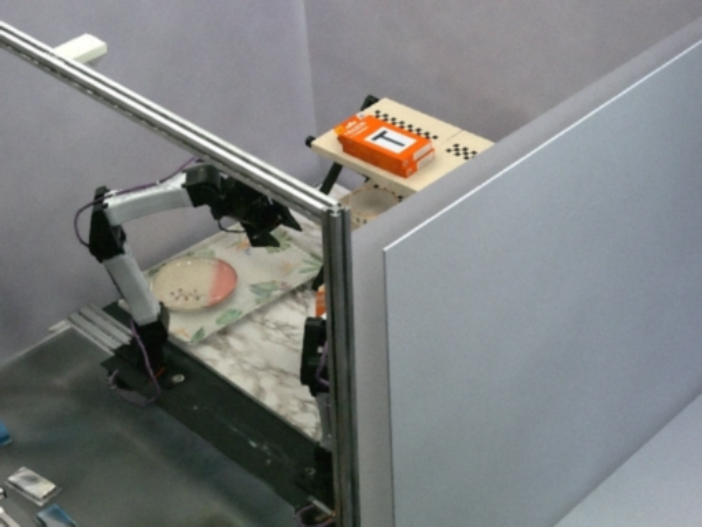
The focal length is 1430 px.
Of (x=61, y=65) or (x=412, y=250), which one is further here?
(x=61, y=65)

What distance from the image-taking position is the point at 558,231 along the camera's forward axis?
234.5 cm

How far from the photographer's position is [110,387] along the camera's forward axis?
3190 mm

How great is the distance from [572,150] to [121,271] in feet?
3.828

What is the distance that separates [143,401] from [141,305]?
0.707ft

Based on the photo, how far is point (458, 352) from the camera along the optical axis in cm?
226.5

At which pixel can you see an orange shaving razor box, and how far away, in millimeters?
[402, 147], 3032 millimeters

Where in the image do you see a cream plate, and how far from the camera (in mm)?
(209, 284), 3455 mm

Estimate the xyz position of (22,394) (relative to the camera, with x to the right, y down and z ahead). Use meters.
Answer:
(-0.731, 0.292, 3.185)

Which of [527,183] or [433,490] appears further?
[433,490]

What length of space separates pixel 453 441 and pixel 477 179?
45.3 cm

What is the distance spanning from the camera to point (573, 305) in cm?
249.0

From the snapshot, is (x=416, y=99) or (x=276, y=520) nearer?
(x=276, y=520)

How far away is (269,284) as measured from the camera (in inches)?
136.13

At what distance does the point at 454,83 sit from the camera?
3281 mm

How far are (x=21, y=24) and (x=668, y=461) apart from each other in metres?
1.614

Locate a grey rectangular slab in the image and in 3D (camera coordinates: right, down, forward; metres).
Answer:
(25, 485), at (-0.668, 0.455, 2.935)

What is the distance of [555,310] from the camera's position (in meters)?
2.450

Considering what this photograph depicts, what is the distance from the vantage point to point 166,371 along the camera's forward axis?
10.550 ft

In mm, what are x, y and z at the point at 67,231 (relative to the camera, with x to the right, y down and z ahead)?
(-653, -74, 3299)
